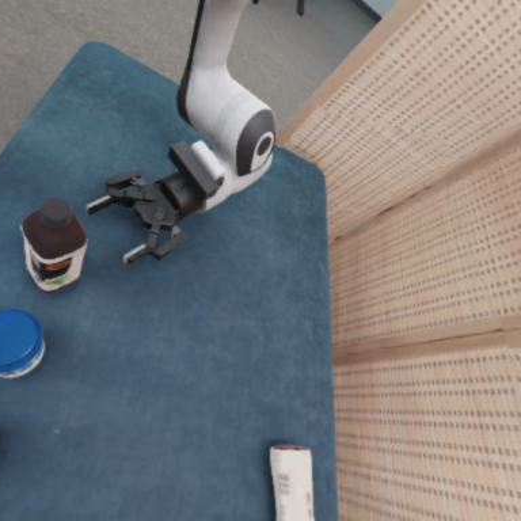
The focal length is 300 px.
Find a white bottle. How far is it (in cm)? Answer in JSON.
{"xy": [291, 494], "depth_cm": 44.0}
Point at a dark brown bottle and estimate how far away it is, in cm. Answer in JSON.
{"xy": [65, 248], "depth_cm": 33.3}
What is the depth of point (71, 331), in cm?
44.0
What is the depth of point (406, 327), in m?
0.78
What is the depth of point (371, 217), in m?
1.06
